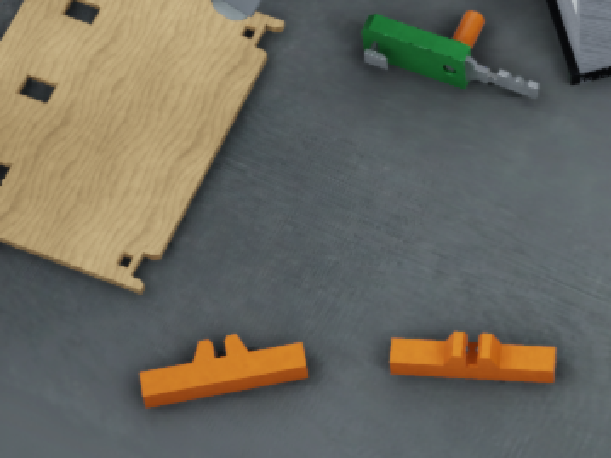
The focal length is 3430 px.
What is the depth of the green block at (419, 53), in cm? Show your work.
Real span ≈ 6.7 cm
Opposite edges: (362, 35), (464, 68)
Span in pixels = sqrt((464 - 362)^2 + (68 - 35)^2) = 107 px
Depth = focal length * real span / span in pixels = 3430 * 6.7 / 107 = 214.8 cm
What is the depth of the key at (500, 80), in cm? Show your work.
Real span ≈ 4.8 cm
Opposite edges: (464, 67), (537, 95)
Span in pixels = sqrt((537 - 464)^2 + (95 - 67)^2) = 78 px
Depth = focal length * real span / span in pixels = 3430 * 4.8 / 78 = 211.1 cm
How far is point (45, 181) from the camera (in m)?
2.068
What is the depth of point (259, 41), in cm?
212.9
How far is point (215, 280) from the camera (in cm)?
204.3
